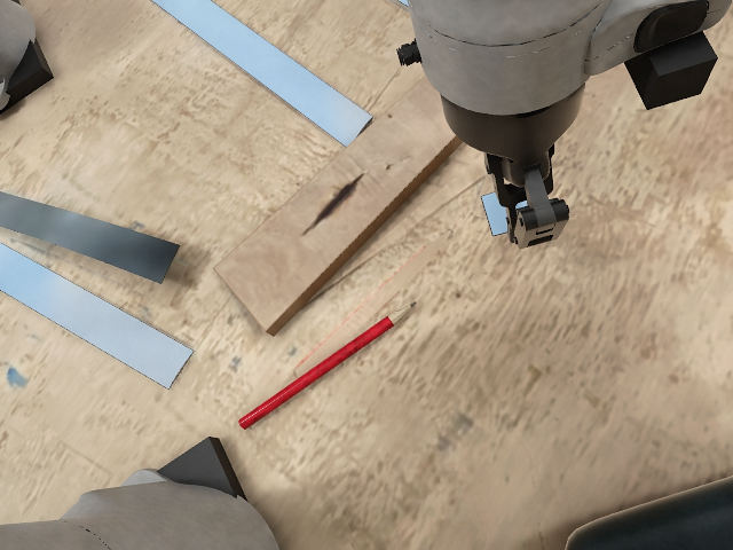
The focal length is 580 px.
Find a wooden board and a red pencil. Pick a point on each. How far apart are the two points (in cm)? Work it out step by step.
Wooden board: at (329, 222), depth ~ 46.1 cm
Red pencil: at (314, 372), depth ~ 43.1 cm
Offset across the image ~ 11.5 cm
Depth offset = 46.1 - 43.1 = 3.0 cm
Distance = sqrt(offset across the image**2 + depth offset**2) = sqrt(11.5**2 + 3.0**2) = 11.9 cm
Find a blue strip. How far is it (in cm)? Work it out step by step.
Location: (75, 313)
Edge pixels: (75, 335), (97, 296)
Size in the image = sqrt((97 - 75)**2 + (335 - 296)**2) = 45 px
Physical size ~ 3.7 cm
Distance = focal length * physical size / size in the image = 580 * 3.7 / 45 = 47.7 cm
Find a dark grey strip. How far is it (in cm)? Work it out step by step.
Location: (108, 248)
Edge pixels: (78, 253), (90, 217)
Size in the image = sqrt((90 - 78)**2 + (253 - 217)**2) = 38 px
Physical size ~ 3.5 cm
Distance = focal length * physical size / size in the image = 580 * 3.5 / 38 = 53.4 cm
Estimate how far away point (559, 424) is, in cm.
38.8
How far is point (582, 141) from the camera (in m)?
0.451
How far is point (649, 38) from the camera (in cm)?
24.7
